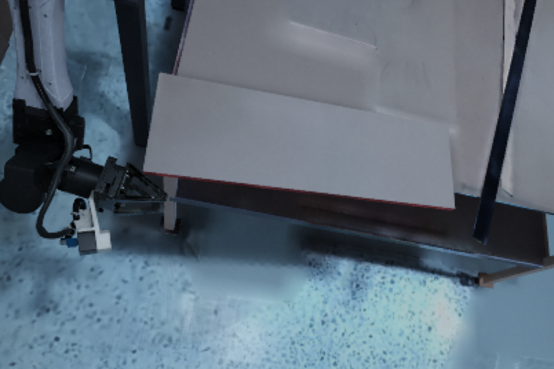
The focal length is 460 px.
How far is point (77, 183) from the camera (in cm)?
69.4
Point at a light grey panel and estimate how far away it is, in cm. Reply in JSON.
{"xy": [204, 128], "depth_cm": 83.3}
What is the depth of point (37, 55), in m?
0.58
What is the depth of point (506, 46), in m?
1.16
